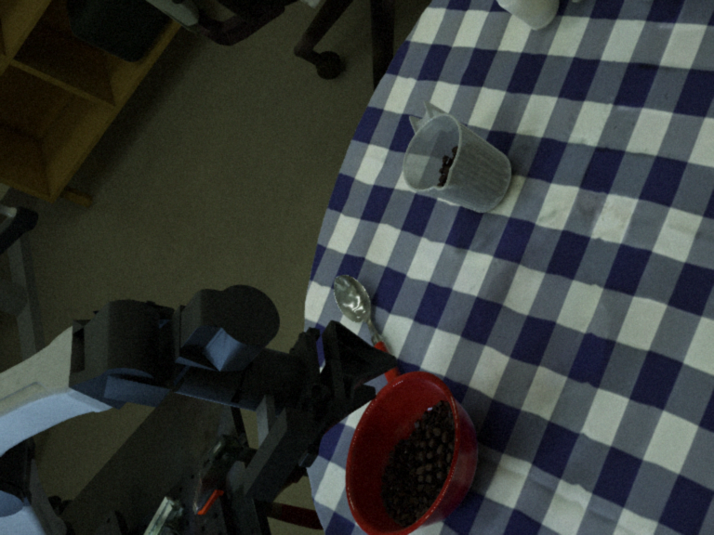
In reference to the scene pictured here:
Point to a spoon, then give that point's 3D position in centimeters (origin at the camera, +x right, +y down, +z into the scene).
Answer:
[352,307], at (-0.5, 4.5, 155.2)

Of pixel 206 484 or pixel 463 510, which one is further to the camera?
pixel 206 484

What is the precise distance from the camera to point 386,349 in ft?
4.852

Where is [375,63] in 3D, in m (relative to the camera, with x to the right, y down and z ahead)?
(0.037, -0.413, 2.825)

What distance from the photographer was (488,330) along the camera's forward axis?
1.376 metres

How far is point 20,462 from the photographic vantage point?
4.366ft

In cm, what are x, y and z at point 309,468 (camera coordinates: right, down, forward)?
(-5.2, 22.1, 152.9)

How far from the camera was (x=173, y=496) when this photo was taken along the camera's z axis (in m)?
1.659

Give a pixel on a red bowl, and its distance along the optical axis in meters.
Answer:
[363,471], 1.389 meters

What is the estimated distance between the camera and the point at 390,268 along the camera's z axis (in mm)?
1534

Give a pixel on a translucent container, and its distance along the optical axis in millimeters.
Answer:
(476, 186), 1396 millimeters

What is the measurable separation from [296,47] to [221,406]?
161.2 centimetres

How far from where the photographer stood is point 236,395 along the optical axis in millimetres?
1210

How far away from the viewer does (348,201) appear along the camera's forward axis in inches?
64.60

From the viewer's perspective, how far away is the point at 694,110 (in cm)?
125.9

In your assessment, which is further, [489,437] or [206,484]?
[206,484]

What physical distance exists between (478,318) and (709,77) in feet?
1.071

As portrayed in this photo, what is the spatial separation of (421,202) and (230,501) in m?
0.405

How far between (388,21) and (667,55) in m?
1.575

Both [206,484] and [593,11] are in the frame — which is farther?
[206,484]
